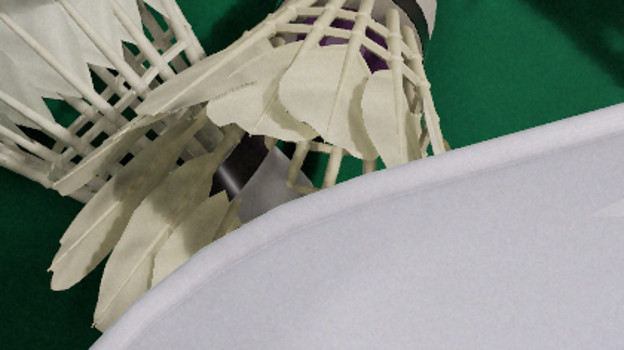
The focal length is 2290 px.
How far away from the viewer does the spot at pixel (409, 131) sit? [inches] 13.3
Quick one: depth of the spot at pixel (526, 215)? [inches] 9.0
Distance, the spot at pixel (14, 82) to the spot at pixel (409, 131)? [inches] 2.5
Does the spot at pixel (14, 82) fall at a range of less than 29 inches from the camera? Yes.
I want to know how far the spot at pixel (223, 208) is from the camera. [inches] 14.5
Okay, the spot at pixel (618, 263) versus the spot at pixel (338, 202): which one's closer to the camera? spot at pixel (338, 202)
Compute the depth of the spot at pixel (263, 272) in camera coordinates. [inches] 8.2
